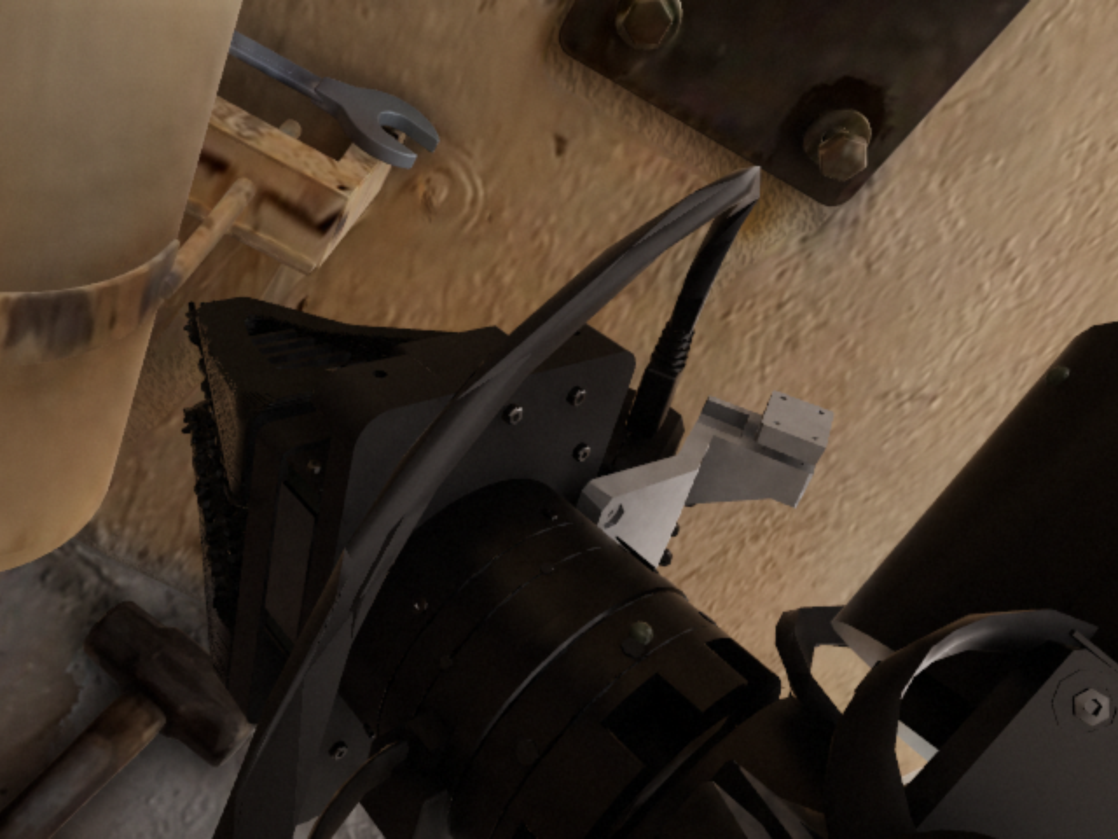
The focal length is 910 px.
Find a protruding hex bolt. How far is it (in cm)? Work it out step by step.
Position in the image: (839, 145)
Opposite edges: (830, 178), (841, 108)
Size in pixels = √((841 - 830)² + (178 - 108)²) = 71 px
Physical size ≈ 2.3 cm
Distance = focal length × physical size / size in pixels = 910 × 2.3 / 71 = 29.5 cm
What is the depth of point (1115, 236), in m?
0.311
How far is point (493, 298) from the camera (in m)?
0.374
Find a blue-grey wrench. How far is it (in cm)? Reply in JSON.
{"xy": [379, 109], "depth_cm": 31.0}
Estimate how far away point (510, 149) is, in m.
0.330
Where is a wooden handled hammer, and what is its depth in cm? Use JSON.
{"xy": [126, 642], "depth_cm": 50.4}
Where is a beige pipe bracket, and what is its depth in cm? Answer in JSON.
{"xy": [310, 217], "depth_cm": 28.9}
